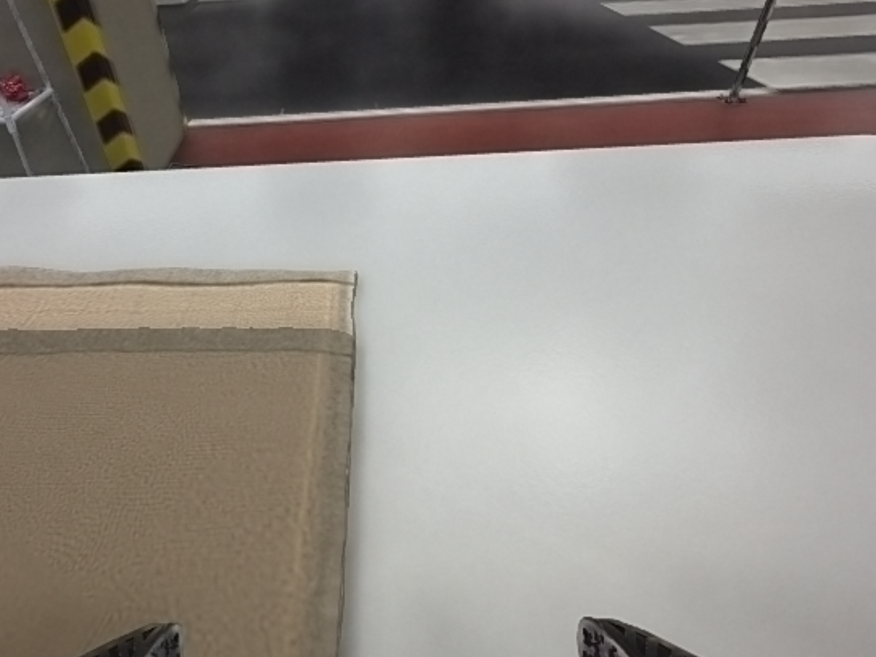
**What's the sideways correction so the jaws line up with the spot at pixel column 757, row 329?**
Right by 19.3 centimeters

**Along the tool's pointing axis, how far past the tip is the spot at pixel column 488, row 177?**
32.7 centimeters

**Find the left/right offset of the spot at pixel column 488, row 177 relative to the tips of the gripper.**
Right by 9.1 centimeters

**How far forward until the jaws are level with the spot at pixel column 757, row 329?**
17.1 centimeters

